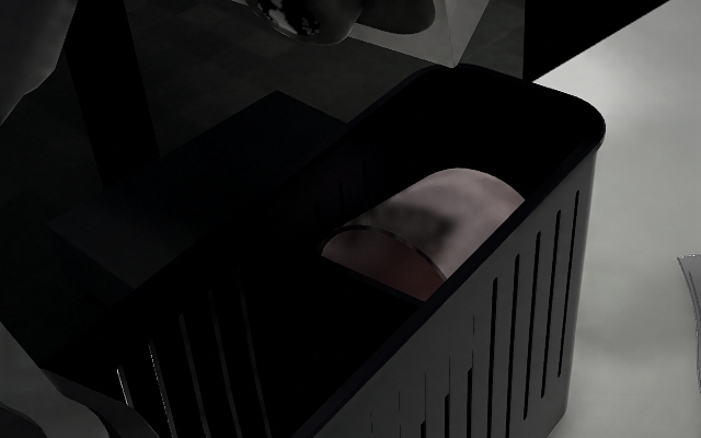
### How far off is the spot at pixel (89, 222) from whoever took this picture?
56.3 inches.

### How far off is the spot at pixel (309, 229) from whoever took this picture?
11.3 inches.

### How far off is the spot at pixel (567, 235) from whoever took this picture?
11.3 inches.

